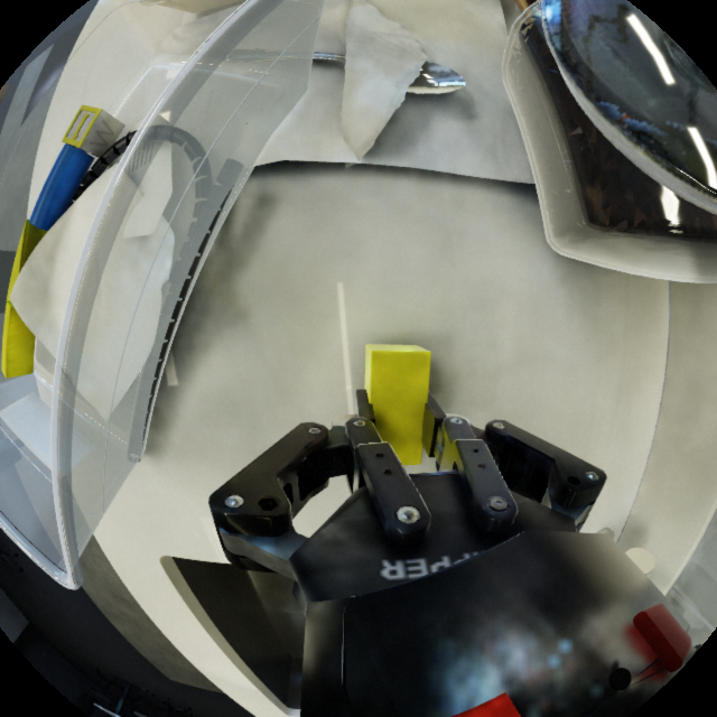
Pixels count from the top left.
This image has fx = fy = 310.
Am I right that point (x=287, y=633) is closer to the camera than point (x=117, y=129), or not?
Options: No | Yes
Answer: No
Estimate the distance that separates the blue cylinder block at (x=53, y=203) and the black segmented rod at (x=192, y=275).
Options: 80 millimeters | 134 millimeters
Answer: 134 millimeters
Work out how far point (x=117, y=129) is from point (x=350, y=662).
Options: 611 millimeters | 282 millimeters
Answer: 282 millimeters
The blue cylinder block at (x=53, y=203) vs point (x=350, y=662), which is nearer the lens?
Options: point (x=350, y=662) | the blue cylinder block at (x=53, y=203)
Answer: point (x=350, y=662)
From where this photo was taken, how far away is the black segmented rod at (x=192, y=275)?
Options: 144 millimeters | 78 millimeters
Answer: 144 millimeters
